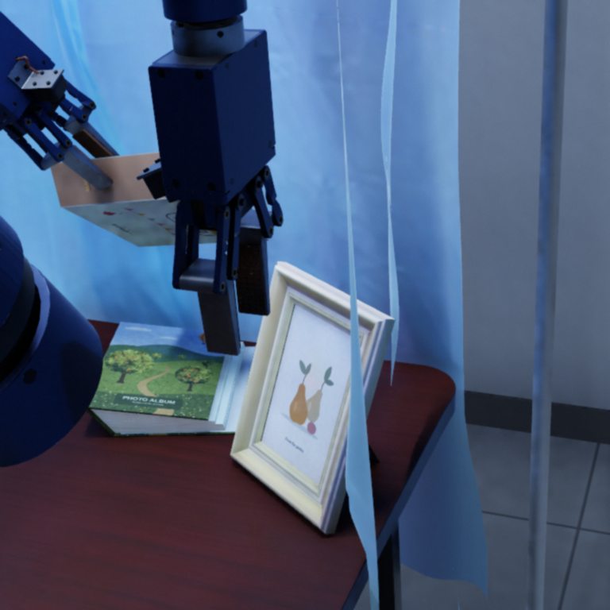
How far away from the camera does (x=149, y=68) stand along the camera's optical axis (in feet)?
1.999

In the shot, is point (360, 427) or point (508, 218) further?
point (508, 218)

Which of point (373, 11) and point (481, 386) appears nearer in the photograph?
point (373, 11)

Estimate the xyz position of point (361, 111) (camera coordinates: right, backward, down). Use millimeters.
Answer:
(58, -1107, -196)

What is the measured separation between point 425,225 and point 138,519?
41.9cm

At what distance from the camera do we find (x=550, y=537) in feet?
6.745

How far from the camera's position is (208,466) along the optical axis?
108.4cm

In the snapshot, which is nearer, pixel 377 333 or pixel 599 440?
pixel 377 333

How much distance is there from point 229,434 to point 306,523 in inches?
6.60

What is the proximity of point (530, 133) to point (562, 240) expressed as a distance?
0.226m

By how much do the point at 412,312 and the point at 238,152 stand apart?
583mm

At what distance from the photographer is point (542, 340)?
1232mm

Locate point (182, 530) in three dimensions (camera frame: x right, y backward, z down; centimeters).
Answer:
(-11.3, -100.1, 20.7)

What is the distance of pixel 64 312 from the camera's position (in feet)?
1.567

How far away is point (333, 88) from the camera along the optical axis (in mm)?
1107

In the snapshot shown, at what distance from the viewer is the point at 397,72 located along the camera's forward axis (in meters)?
1.079

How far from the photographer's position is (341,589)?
917 millimetres
